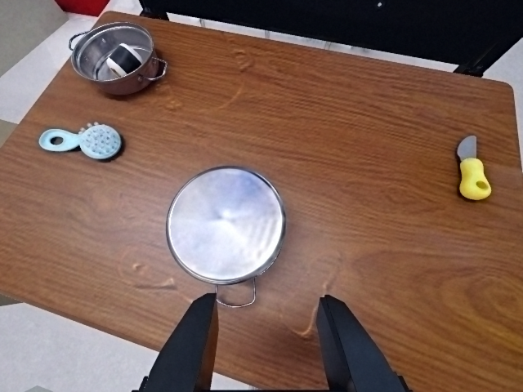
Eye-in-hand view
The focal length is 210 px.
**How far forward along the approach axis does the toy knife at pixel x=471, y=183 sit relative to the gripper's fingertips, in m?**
0.121 m ahead.

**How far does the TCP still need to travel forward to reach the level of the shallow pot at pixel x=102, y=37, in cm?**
Around 27.0 cm forward.

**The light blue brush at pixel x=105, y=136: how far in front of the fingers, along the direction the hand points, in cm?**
16.9 cm or so.

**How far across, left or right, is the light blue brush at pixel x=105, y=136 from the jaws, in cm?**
Should be 18.2 cm left.

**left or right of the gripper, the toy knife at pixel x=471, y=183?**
For the toy knife at pixel x=471, y=183, it's right.

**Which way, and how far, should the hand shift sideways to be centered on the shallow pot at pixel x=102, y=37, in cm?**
Roughly 21.9 cm left for the shallow pot at pixel x=102, y=37.

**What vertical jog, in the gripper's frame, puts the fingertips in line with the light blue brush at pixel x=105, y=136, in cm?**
In the gripper's own frame, the vertical correction needed to align with the light blue brush at pixel x=105, y=136 is 6.1 cm up.

